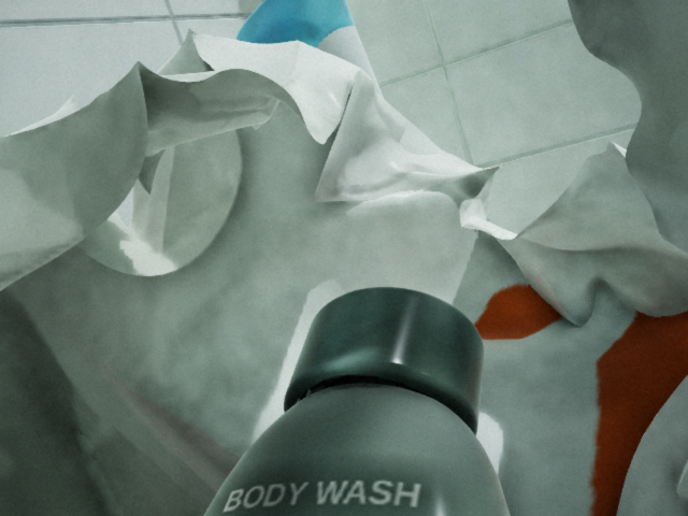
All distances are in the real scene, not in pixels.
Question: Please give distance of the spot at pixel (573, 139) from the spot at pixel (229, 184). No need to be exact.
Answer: 32 cm

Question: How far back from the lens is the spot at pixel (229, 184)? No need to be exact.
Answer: 20 cm

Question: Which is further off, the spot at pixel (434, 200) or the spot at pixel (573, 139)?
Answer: The spot at pixel (573, 139)

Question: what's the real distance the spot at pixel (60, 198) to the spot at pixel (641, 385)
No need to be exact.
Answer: 13 cm

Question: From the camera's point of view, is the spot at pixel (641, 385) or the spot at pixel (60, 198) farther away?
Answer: The spot at pixel (641, 385)

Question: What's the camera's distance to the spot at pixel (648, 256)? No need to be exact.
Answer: 17 cm

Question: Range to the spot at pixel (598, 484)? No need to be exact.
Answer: 14 cm

